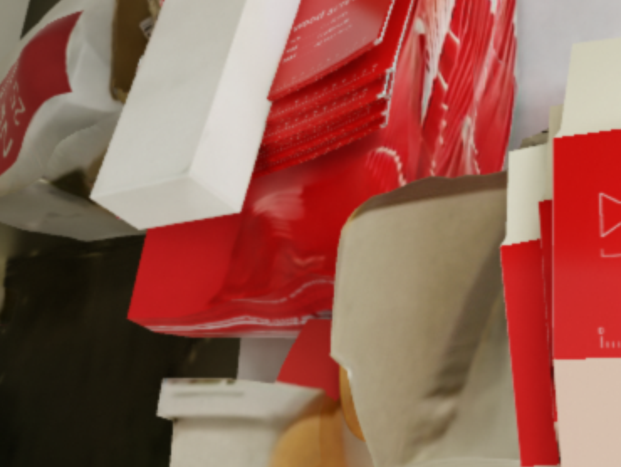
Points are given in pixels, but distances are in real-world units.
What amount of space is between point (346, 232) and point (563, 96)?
1.001 feet

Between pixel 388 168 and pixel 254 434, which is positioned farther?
pixel 254 434

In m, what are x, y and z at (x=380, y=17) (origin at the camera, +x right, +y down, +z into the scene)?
(0.049, -0.150, 0.654)

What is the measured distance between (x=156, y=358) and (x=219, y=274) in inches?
63.21

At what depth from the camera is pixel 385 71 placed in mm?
643

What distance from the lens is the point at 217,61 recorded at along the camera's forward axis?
0.713 metres

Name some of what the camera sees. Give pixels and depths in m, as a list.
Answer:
- white block (215,108): 0.690 m
- flat red carton (328,29): 0.719 m

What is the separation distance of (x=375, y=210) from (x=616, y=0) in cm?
35.0

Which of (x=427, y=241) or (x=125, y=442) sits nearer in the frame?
(x=427, y=241)

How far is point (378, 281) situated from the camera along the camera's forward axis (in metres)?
0.541

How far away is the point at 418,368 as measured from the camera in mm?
510

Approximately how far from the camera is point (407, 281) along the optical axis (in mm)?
529

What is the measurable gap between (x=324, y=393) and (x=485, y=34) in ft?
0.990

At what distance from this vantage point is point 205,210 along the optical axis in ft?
2.327

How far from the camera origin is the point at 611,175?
1.224 ft

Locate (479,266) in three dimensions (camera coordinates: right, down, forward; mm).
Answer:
(88, 17, 504)

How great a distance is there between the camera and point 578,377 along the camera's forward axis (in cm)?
34.9

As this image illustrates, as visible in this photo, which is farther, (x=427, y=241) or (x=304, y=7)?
(x=304, y=7)
